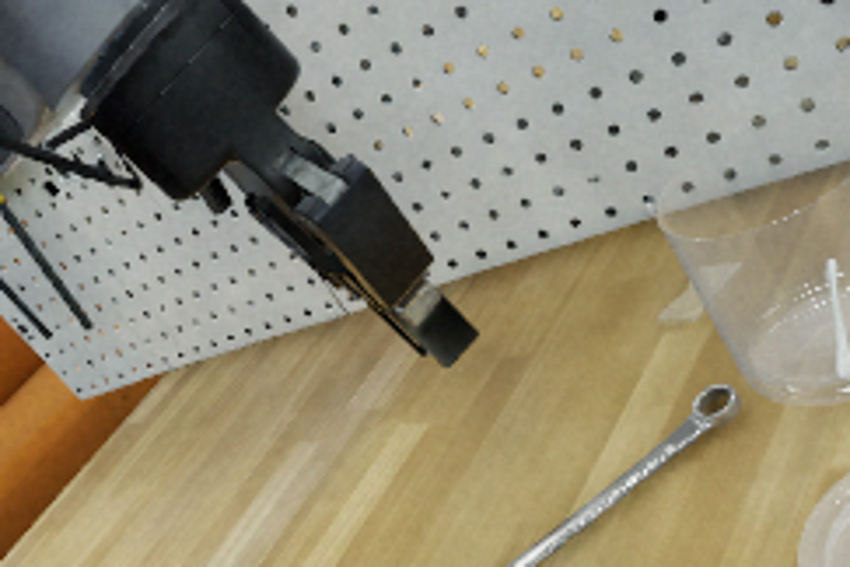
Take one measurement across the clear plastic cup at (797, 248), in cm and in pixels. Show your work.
Real span ≈ 12.4 cm
Opposite edges: (755, 122), (848, 402)
Span in the image = √((848 - 755)² + (402 - 122)²) = 295 px
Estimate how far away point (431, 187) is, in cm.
62.6
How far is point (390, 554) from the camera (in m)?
0.483
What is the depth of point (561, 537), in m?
0.409
